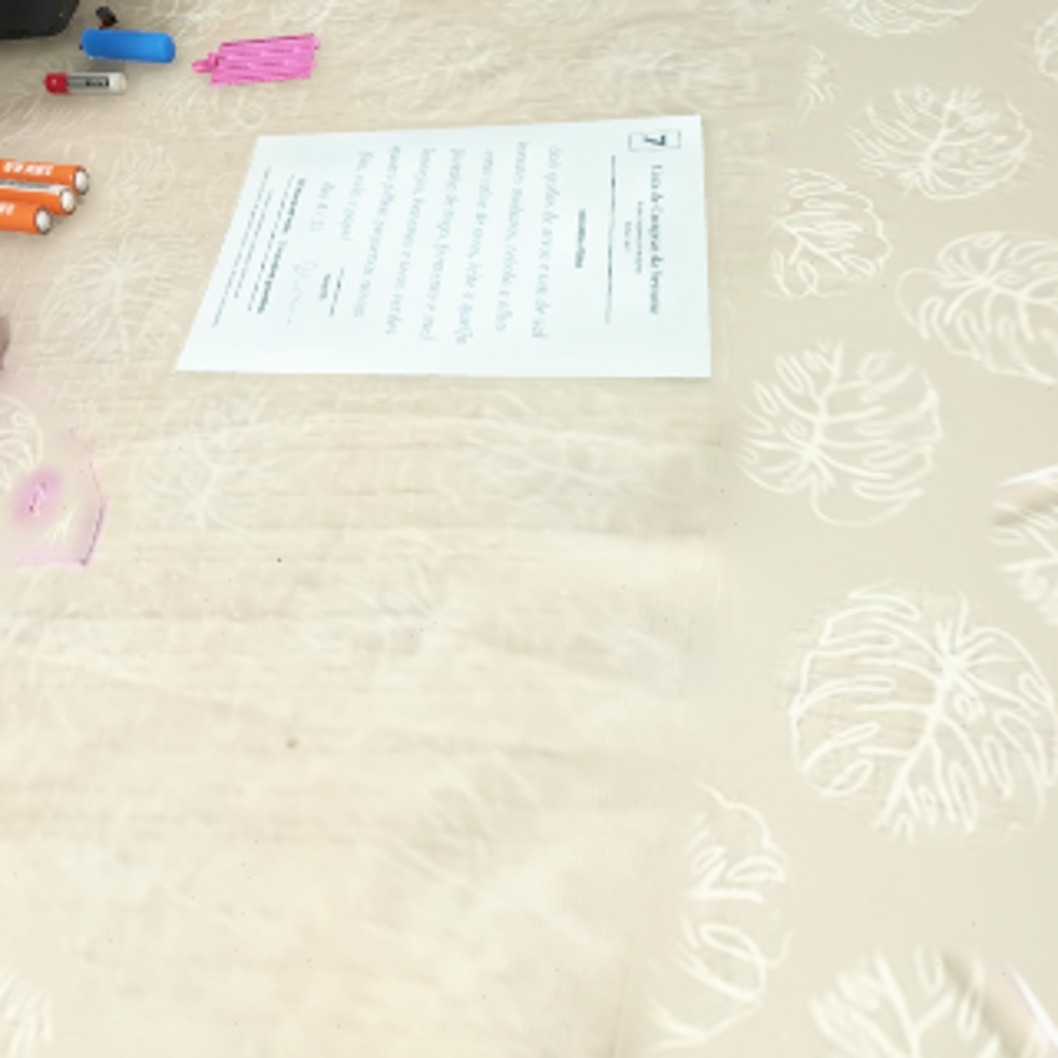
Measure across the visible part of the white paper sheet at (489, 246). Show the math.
Actual span ≈ 21.4 cm
Edges: (222, 246), (706, 246)
Span in pixels = 706 − 222 = 484 px
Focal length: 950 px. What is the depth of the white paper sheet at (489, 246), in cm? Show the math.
Depth = focal length × actual span ÷ span in pixels = 950 × 21.4 ÷ 484 = 42.0 cm
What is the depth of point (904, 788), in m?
0.278
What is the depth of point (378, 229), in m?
0.426
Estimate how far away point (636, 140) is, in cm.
43.6
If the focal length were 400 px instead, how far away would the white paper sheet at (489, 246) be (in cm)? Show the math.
Depth = focal length × actual span ÷ span in pixels = 400 × 21.4 ÷ 484 = 17.7 cm
